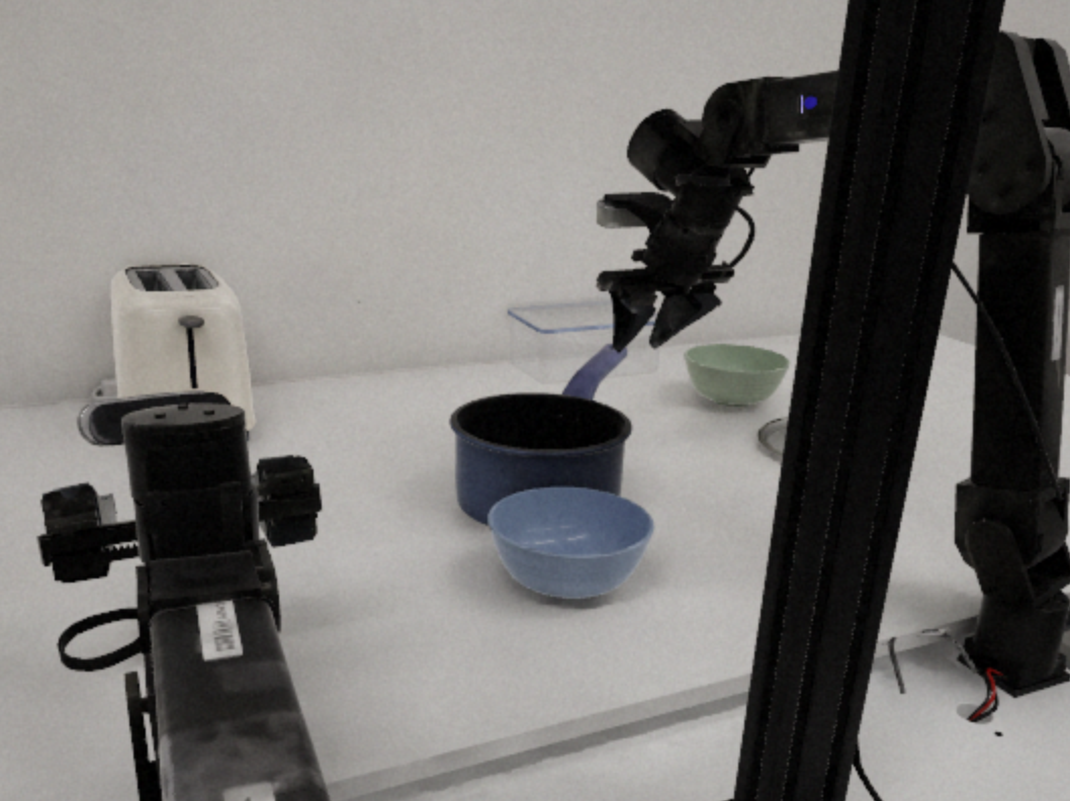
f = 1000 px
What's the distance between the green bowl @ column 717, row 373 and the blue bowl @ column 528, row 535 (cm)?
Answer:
48cm
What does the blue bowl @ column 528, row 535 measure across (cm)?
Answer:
12cm
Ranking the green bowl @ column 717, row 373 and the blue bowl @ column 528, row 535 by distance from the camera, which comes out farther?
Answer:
the green bowl
